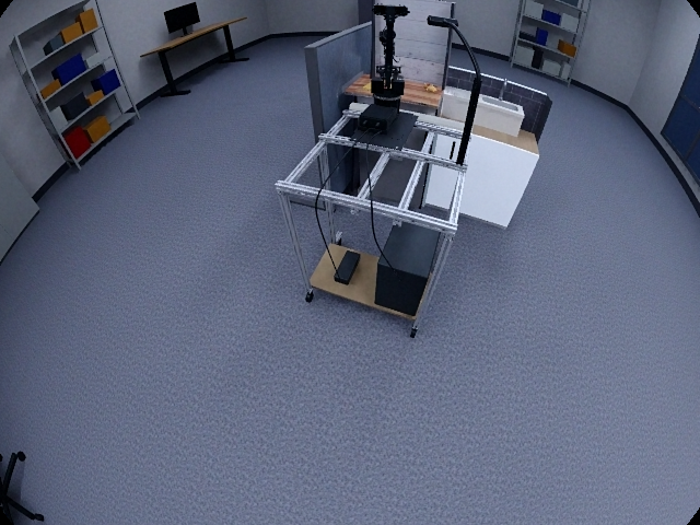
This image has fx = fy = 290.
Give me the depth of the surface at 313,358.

1.1 meters

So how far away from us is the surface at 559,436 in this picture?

0.8 meters

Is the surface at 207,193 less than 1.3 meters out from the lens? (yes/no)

no

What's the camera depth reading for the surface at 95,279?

1.3 meters

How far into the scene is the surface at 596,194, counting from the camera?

1.6 meters

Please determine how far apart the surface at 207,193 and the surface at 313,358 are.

1.3 meters

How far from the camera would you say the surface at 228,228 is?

1.5 meters

